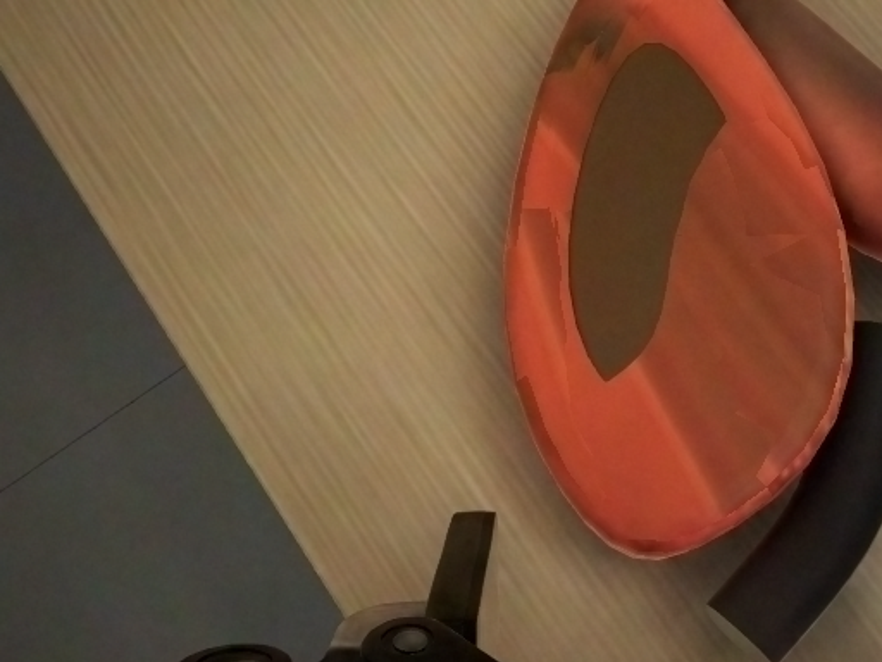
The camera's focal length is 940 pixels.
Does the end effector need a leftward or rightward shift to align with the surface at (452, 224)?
left
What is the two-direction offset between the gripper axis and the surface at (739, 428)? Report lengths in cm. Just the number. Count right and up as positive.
[+0.2, +1.6]
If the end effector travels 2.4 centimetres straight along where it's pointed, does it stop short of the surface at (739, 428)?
no
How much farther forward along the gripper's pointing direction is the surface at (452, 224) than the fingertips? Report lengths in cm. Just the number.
7.5
